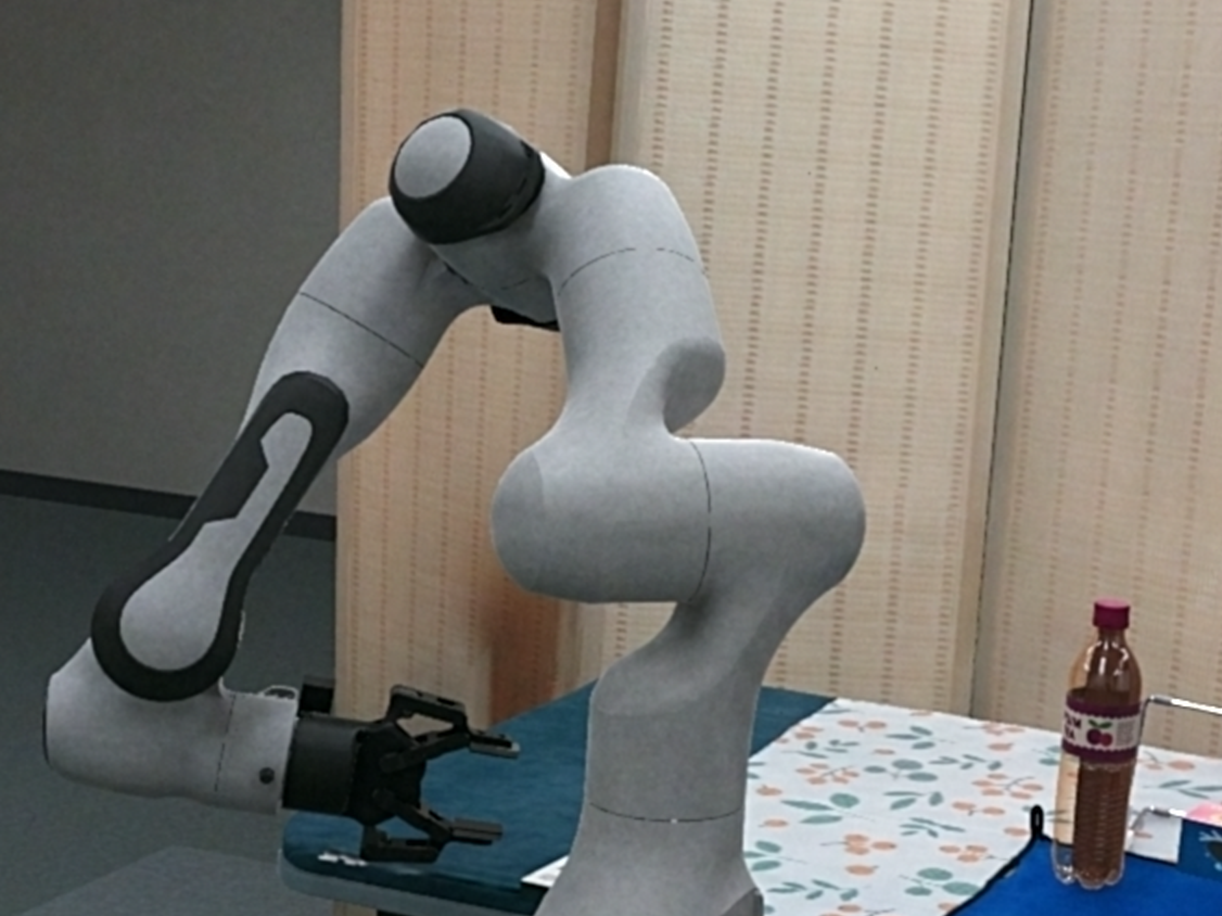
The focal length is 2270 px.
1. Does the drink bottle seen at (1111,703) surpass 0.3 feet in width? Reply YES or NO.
NO
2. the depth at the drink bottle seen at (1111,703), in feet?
6.2
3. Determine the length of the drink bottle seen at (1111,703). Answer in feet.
0.7
